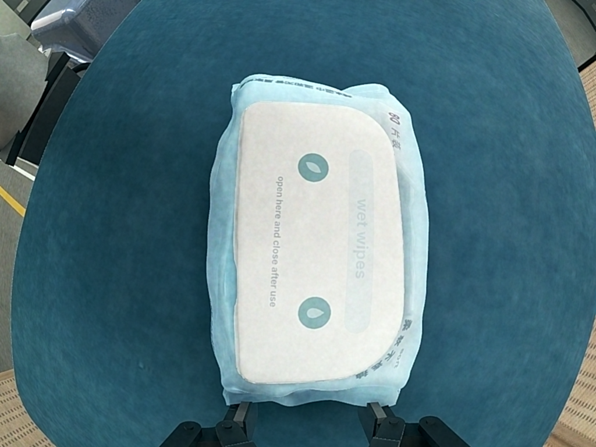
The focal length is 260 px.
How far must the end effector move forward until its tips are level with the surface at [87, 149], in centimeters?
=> 2.3 cm.
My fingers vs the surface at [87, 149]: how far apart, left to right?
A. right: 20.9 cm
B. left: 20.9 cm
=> B
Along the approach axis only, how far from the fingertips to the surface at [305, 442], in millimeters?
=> 20 mm.
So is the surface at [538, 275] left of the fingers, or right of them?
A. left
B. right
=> B
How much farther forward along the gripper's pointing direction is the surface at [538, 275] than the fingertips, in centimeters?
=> 2.0 cm.
